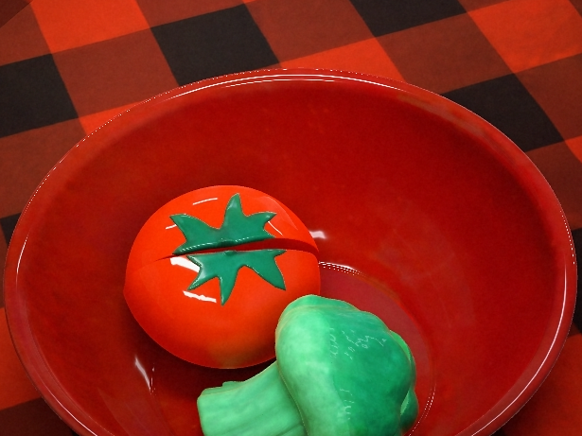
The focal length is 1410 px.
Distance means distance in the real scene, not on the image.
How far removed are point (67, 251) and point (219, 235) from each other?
0.05 m

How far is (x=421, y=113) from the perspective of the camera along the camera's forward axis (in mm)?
446

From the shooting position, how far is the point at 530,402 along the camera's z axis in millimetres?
432

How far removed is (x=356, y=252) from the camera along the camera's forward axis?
0.47 metres

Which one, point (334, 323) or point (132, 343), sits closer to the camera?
point (334, 323)

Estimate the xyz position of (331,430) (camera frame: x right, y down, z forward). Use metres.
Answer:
(0.011, 0.057, 0.375)

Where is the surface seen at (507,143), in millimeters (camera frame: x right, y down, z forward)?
(66, -23, 429)

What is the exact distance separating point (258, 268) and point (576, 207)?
130 millimetres

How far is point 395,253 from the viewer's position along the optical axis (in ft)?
1.52

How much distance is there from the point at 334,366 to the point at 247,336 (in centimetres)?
4.2

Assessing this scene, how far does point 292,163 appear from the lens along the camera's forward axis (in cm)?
46.8

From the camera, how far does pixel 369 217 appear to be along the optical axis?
467 mm

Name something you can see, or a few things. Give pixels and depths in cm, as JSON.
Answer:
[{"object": "toy tomato", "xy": [262, 258], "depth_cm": 41.8}]

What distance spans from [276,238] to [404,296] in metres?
0.06

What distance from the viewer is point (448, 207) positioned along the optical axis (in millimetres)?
451

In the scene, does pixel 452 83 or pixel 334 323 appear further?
pixel 452 83

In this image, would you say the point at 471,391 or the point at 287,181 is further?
the point at 287,181

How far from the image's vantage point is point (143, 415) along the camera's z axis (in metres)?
0.43
